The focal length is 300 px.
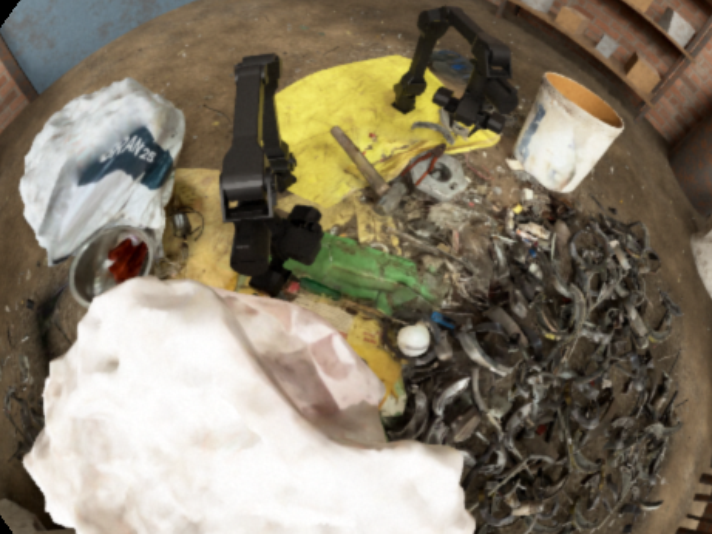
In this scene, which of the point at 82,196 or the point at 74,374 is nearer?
the point at 74,374

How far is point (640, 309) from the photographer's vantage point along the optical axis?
749mm

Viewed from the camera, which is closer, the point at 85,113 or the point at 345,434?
the point at 345,434

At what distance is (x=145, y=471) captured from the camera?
0.810ft

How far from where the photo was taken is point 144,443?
0.254m

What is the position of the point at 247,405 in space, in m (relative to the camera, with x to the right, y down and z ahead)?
(-0.095, 0.120, 0.235)

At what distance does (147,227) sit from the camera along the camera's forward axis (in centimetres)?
61.9

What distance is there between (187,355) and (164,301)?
58mm

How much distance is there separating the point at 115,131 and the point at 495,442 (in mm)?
1055

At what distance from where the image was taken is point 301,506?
244 mm

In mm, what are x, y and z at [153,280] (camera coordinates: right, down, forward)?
(-216, 13, 275)

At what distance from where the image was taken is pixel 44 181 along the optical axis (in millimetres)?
402

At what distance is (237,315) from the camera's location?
287 millimetres

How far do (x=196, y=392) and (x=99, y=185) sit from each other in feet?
1.946

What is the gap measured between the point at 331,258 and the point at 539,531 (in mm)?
894

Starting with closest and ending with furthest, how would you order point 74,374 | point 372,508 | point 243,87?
point 372,508 → point 74,374 → point 243,87

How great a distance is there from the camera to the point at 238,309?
295 millimetres
